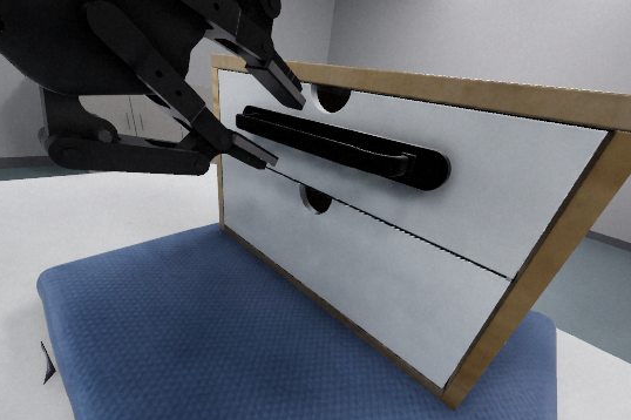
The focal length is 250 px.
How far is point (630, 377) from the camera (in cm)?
29.5
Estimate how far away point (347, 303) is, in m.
0.235
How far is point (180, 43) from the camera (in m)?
0.107
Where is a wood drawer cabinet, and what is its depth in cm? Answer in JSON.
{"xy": [513, 183], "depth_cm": 13.0}
